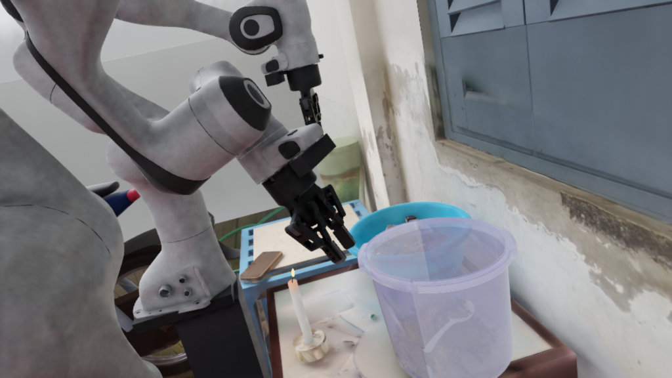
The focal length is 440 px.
The lavender plastic bucket at [415, 260] has a depth from the camera of 70.7 centimeters.
Pixel [143, 377] has a depth from the camera of 32.1 centimeters.
The gold phone at [266, 256] has a depth from the camera of 138.1 centimeters.
The candle holder at [309, 348] has a depth from the camera of 69.2 centimeters.
